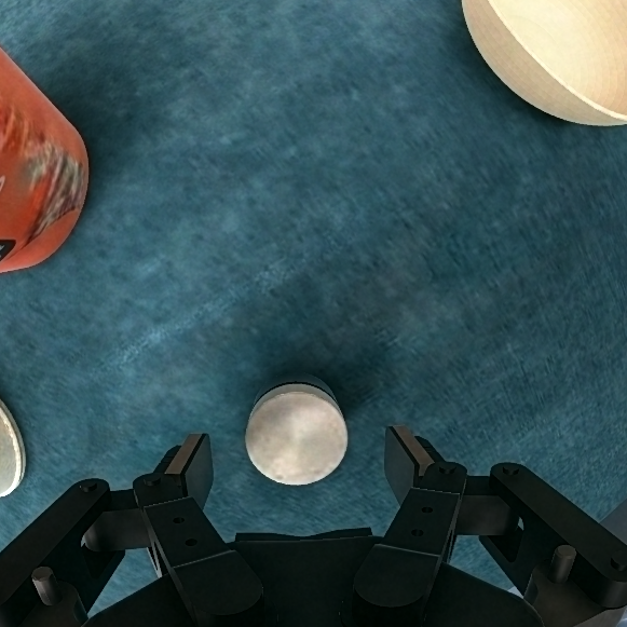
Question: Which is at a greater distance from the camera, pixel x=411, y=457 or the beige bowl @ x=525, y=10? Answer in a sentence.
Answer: Between pixel x=411, y=457 and the beige bowl @ x=525, y=10, the one lying at greater depth is the beige bowl @ x=525, y=10.

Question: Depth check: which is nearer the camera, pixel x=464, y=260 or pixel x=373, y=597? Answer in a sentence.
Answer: For pixel x=464, y=260 versus pixel x=373, y=597, closer to the camera is pixel x=373, y=597.

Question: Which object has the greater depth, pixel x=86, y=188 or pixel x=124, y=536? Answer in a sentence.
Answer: Of the two, pixel x=86, y=188 and pixel x=124, y=536, the farther is pixel x=86, y=188.

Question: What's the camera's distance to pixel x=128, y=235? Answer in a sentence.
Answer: From the viewpoint of this photo, pixel x=128, y=235 is 17.1 centimetres away.

